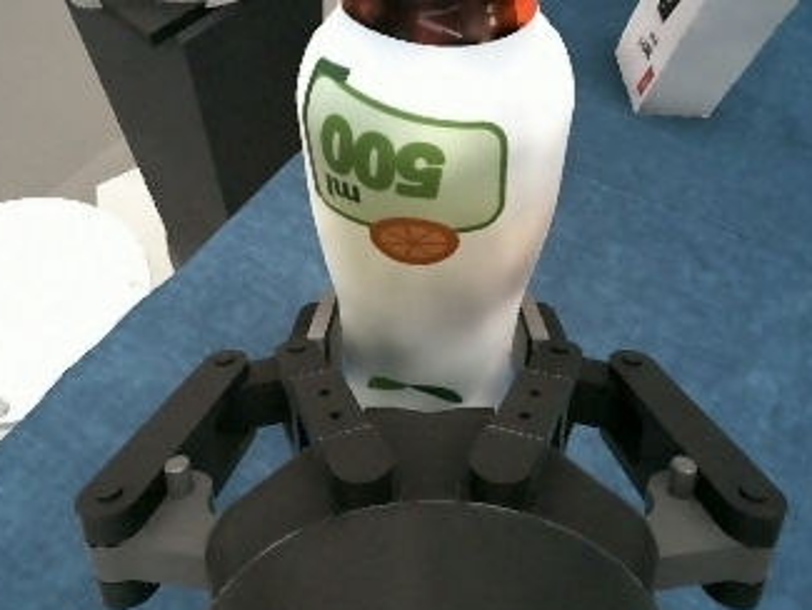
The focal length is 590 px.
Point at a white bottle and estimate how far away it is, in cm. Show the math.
Location: (430, 233)
Edges: (305, 168), (561, 168)
Apparent size = 561 - 305 = 256 px
Real size ~ 5.8 cm
Distance = focal length * real size / apparent size = 590 * 5.8 / 256 = 13.4 cm
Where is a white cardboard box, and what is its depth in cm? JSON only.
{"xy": [678, 43], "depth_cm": 36.3}
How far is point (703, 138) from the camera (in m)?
0.412
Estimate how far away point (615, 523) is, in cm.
10.9
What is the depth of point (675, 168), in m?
0.394
